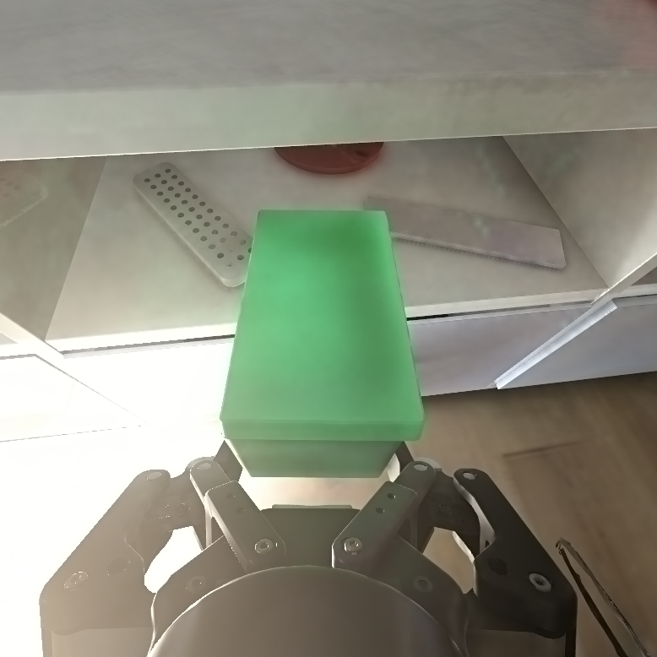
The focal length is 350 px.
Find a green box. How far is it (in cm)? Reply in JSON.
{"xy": [340, 324], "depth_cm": 16.4}
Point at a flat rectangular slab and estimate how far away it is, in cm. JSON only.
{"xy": [408, 215], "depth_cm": 37.1}
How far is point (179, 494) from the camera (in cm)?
13.9
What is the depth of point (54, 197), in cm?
32.0
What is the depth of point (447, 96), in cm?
15.5
